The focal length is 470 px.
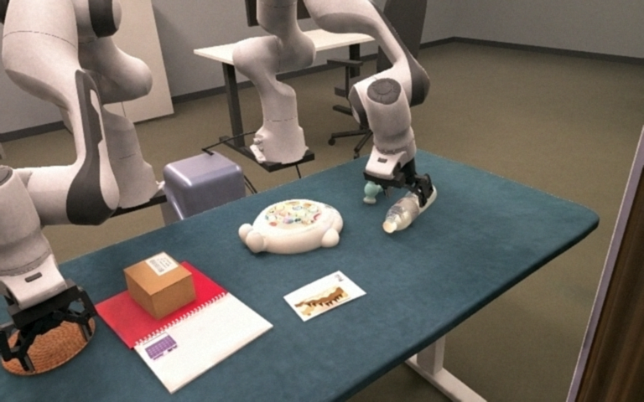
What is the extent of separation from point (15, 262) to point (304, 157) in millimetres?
994

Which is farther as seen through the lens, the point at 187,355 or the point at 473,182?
the point at 473,182

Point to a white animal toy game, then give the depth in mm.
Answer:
[269, 233], 1092 mm

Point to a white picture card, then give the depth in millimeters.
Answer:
[301, 301], 936 millimeters

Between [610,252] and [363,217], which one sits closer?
[610,252]

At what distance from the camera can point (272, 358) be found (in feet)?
2.666

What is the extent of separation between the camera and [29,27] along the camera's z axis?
75.1 cm

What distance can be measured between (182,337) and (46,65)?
0.514 m

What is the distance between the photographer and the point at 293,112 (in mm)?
1486

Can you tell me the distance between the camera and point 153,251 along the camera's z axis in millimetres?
1131

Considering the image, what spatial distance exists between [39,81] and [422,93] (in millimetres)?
725

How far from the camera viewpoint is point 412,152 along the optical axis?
1.022m

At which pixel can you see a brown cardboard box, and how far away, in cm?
[164,275], 92.3 cm

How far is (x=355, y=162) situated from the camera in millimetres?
1540

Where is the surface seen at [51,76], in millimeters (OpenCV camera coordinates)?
(-433, -199, 750)

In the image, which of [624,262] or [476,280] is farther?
[476,280]

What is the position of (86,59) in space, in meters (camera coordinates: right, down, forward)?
(-0.534, -0.321, 1.065)

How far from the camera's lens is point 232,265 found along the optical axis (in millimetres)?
1061

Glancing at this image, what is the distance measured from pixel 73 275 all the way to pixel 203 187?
0.474 m

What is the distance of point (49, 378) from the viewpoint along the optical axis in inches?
31.38
